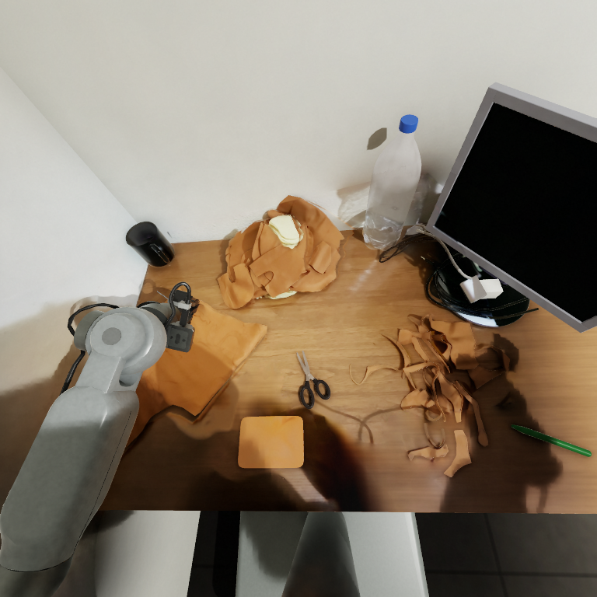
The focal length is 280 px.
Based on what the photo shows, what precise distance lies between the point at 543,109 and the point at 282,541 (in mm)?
1201

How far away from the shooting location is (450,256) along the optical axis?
25.06 inches

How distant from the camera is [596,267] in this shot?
0.456m

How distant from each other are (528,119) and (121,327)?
0.637 m

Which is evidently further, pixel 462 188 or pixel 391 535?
pixel 391 535

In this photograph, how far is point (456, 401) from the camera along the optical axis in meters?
0.564

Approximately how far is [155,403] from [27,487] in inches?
13.08

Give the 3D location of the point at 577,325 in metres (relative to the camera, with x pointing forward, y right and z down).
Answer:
(0.538, 0.540, 0.052)

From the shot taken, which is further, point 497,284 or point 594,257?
point 497,284

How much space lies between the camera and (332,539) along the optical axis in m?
0.566

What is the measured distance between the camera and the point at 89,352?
35.9 cm

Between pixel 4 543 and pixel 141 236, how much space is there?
2.184 ft

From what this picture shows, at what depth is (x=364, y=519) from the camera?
34.64 inches

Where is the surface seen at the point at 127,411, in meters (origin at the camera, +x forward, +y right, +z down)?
(0.364, -0.224, 0.148)

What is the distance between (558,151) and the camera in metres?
0.402

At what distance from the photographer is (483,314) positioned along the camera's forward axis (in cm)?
63.0
